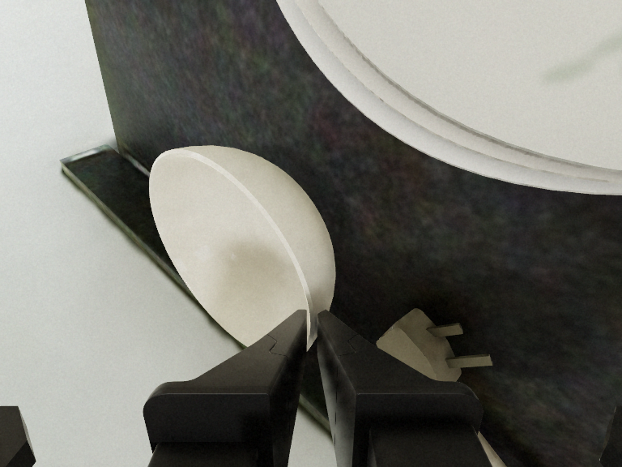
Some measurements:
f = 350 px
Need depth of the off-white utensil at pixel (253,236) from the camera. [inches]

8.5

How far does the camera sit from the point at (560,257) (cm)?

14.6

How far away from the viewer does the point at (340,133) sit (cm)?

18.5

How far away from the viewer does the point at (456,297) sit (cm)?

19.1

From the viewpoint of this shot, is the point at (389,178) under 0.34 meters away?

yes

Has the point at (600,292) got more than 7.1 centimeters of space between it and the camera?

yes

